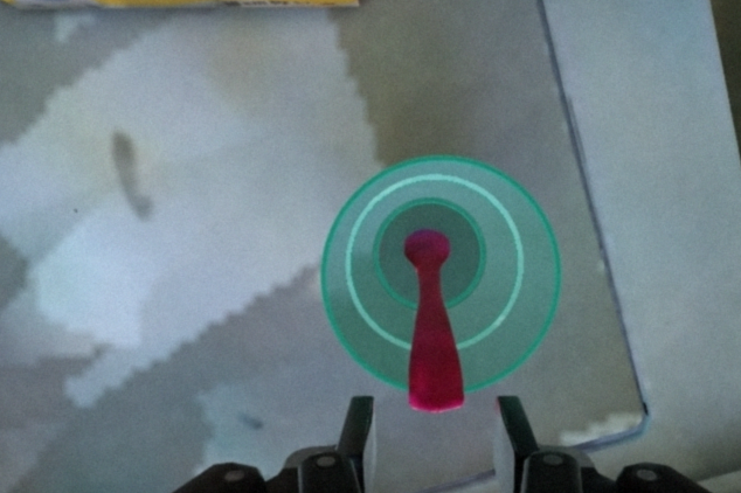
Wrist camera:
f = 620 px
whats the distance gripper tips -> pixel column 13, row 409
I need it in meters.
Around 0.313m to pixel column 13, row 409.

How much does the wrist need to advance for the fingertips to be even with the red handled spoon (meters)?
About 0.042m, forward only.

Report the distance pixel column 187, row 12 lies ahead of the fingertips along the gripper's heading. I need it in meters.
Looks like 0.202m.

In the gripper's own frame, what is the left/right and up/down move toward pixel column 187, row 12 (meters)?
It needs 0.128m left and 0.148m up.

